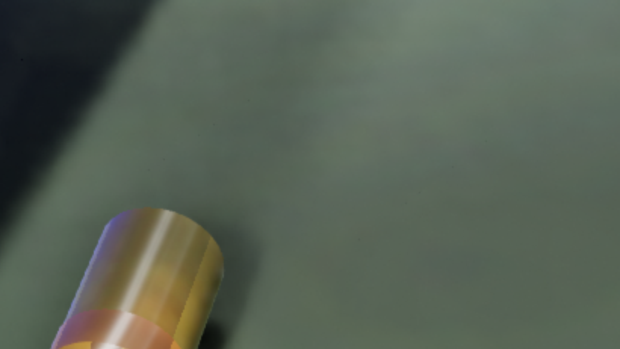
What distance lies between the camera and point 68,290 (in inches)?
9.70

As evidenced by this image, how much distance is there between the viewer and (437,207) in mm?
258

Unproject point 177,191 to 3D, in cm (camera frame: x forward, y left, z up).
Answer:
(25.8, 1.4, -0.2)

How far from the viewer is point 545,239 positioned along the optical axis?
0.255 meters

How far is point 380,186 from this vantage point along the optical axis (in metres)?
0.260

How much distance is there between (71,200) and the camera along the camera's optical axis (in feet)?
0.842

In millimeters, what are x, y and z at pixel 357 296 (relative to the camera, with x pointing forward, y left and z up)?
(247, -5, -13)

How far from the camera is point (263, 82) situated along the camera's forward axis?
27.2 centimetres

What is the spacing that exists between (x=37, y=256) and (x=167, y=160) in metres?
0.020

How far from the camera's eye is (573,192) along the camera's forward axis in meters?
0.260

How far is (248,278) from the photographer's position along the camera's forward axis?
24.9cm

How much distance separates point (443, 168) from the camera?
262 mm

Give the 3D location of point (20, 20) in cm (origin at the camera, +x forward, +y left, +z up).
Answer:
(27.9, 3.4, 1.8)
